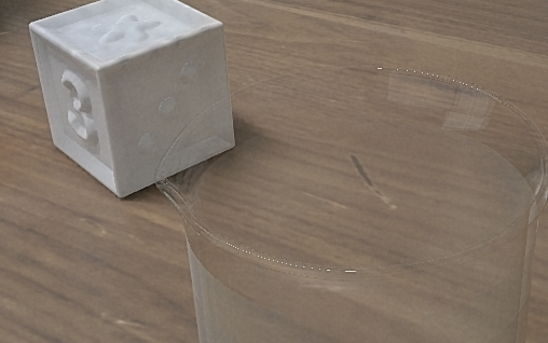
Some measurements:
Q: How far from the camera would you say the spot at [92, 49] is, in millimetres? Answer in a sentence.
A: I'd estimate 332 millimetres.
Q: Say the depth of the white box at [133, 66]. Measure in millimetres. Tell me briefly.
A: 323 millimetres.
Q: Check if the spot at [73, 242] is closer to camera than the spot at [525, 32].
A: yes
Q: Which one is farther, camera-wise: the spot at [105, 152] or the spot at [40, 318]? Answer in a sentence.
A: The spot at [105, 152] is the farther one.
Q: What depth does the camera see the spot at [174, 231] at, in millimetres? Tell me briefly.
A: Somewhere near 325 millimetres.
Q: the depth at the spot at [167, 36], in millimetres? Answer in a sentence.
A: The depth is 338 millimetres.
